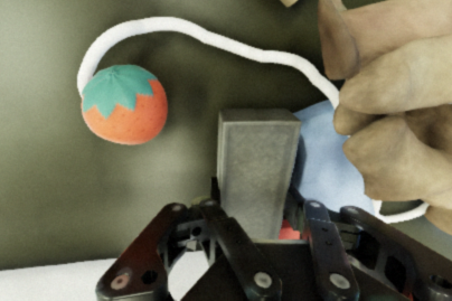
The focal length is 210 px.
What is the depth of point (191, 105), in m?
0.147
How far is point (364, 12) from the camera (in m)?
0.092
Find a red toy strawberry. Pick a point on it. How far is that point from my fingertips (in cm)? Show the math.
Where the fingertips would meet: pixel (247, 188), depth ≈ 17.1 cm
Red toy strawberry: pixel (140, 109), depth ≈ 10.4 cm
Ahead = object depth − fingertip depth = 10.4 − 17.1 = -6.7 cm
Right of the fingertips ≈ -6.6 cm
Down from the fingertips ≈ -5.5 cm
Straight-line distance = √(ahead² + right² + down²) = √((-6.7)² + (-6.6)² + (-5.5)²) = 10.9 cm
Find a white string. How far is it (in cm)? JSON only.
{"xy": [247, 50], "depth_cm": 12.2}
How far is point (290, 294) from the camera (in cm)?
7.0
